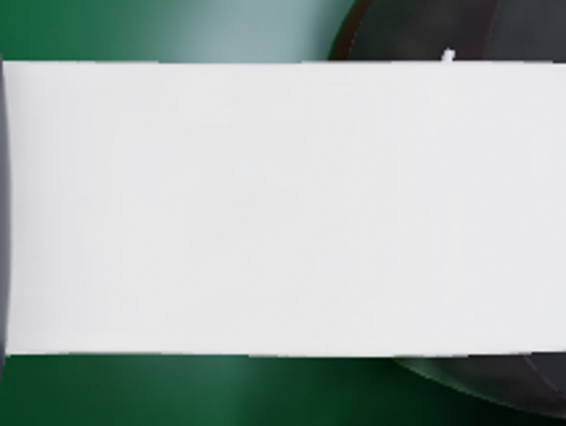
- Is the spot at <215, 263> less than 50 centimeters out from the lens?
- Yes.
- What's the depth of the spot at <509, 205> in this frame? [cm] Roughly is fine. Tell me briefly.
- The camera sees the spot at <509, 205> at a depth of 19 centimeters.
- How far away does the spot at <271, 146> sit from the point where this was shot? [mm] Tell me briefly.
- The distance between the lens and the spot at <271, 146> is 187 millimeters.
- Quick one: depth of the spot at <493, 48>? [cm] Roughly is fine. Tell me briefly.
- Relative to the camera, the spot at <493, 48> sits at a depth of 27 centimeters.
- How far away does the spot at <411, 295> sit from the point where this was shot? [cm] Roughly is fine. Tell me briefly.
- Seen from the camera, the spot at <411, 295> lies at a depth of 18 centimeters.
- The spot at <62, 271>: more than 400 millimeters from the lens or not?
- No.
